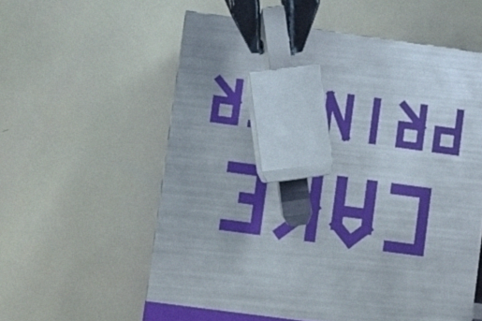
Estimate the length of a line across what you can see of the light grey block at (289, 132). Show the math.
True size ≈ 6.0 cm
Endpoints: (273, 6), (302, 224)
Apparent size = √((302 - 273)² + (224 - 6)²) = 220 px
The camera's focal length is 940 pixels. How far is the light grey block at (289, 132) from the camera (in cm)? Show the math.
Distance from the camera = focal length × true size / apparent size = 940 × 6.0 / 220 = 25.6 cm
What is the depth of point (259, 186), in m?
0.298
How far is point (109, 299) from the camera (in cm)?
37.4
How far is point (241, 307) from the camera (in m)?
0.296
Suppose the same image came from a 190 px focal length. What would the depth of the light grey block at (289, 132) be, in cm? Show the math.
Distance from the camera = focal length × true size / apparent size = 190 × 6.0 / 220 = 5.2 cm
